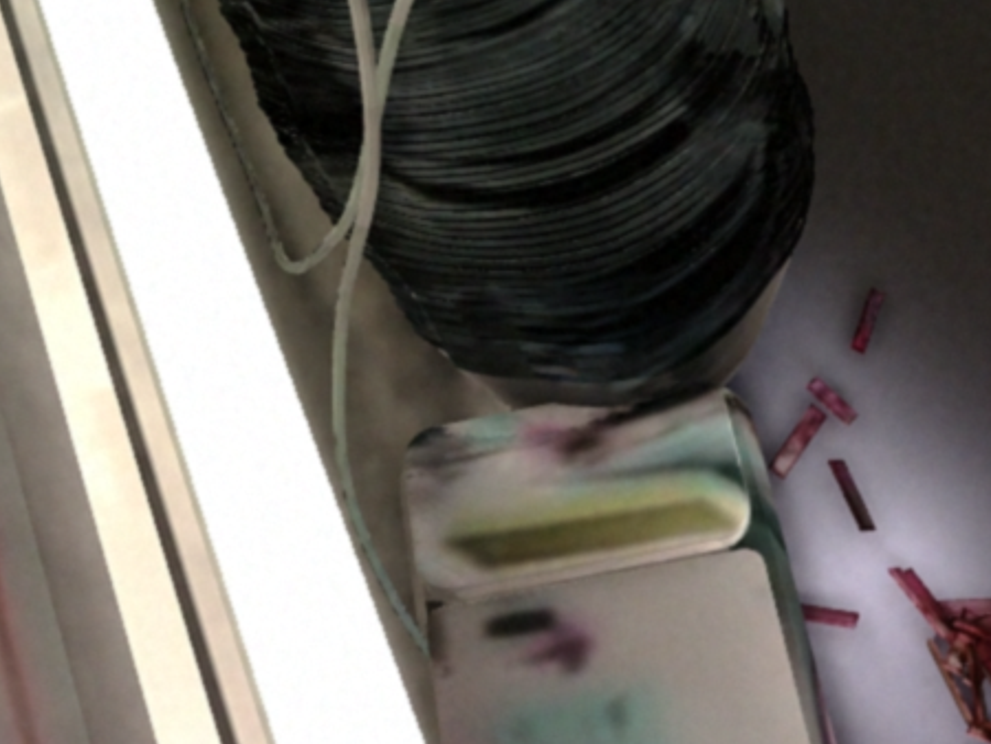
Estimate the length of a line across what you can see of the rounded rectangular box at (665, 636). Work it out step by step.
True span: about 12.2 cm
Edges: (425, 679), (801, 613)
Span in the image = sqrt((801 - 425)^2 + (679 - 613)^2) = 382 px
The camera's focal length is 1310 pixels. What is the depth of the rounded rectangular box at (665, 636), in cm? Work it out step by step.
Depth = focal length * true span / span in the image = 1310 * 12.2 / 382 = 41.8 cm
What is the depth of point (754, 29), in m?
0.449
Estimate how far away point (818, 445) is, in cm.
46.0
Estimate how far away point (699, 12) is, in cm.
46.2
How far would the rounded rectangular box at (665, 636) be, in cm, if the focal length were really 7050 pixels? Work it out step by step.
Depth = focal length * true span / span in the image = 7050 * 12.2 / 382 = 225.2 cm
